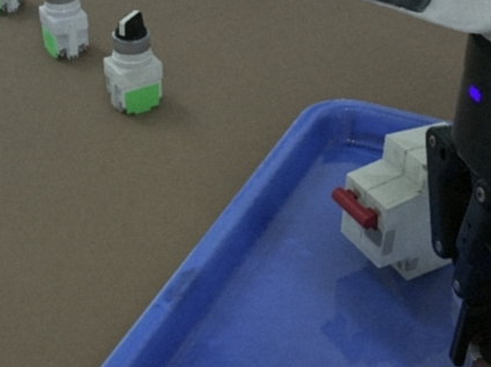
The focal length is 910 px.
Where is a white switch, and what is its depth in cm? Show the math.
Pixel: (127, 82)
Endpoints: (133, 10), (133, 112)
Apparent size = 112 - 10 = 102 px
True size ≈ 7.5 cm
Distance from the camera = focal length × true size / apparent size = 910 × 7.5 / 102 = 66.9 cm
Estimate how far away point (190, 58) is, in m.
0.744
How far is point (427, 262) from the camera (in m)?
0.511
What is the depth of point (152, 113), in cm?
67.1
